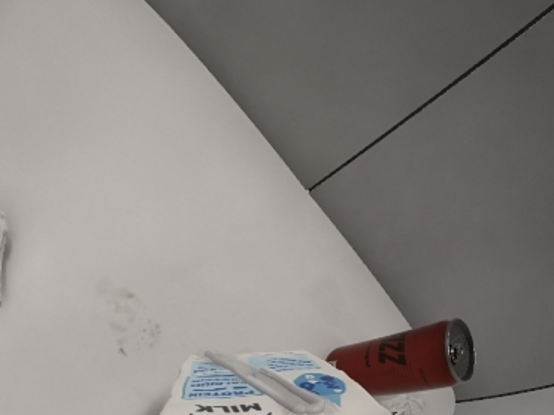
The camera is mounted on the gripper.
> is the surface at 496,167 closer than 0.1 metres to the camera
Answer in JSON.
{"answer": false}
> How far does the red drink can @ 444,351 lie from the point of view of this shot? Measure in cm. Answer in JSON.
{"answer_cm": 25.5}
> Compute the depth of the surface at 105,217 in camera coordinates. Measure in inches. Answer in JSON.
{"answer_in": 11.3}
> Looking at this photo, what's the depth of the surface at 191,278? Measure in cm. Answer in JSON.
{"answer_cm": 31.4}
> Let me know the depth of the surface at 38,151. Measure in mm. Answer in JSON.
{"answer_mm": 271}
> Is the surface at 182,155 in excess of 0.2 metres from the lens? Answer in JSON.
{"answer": true}
